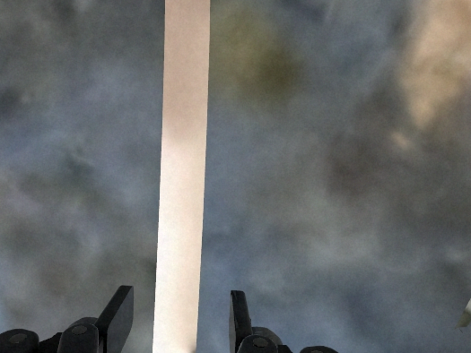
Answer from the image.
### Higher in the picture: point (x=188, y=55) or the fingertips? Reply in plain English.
Point (x=188, y=55) is higher in the picture.

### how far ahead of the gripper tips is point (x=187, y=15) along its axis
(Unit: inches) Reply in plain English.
For the fingertips to be even with point (x=187, y=15), the arm must advance 0.3 inches.

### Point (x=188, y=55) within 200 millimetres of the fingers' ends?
Yes

